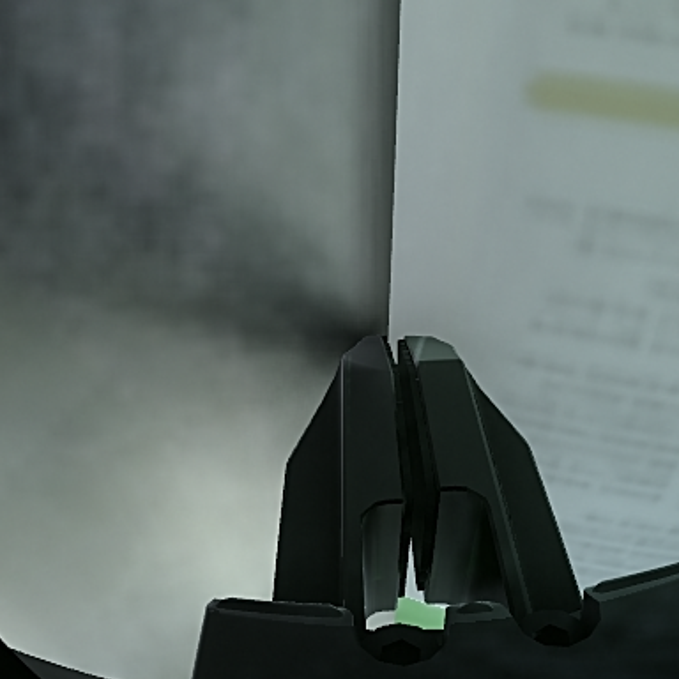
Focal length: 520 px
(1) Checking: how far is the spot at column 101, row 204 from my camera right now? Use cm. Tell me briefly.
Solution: About 6.4cm from the camera.
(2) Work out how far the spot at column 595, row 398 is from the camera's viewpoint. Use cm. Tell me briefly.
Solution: 8.9cm from the camera.
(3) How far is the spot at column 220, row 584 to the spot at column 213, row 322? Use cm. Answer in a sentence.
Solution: They're about 7.1cm apart.
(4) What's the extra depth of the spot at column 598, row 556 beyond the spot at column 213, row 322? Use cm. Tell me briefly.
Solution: by 2.5cm
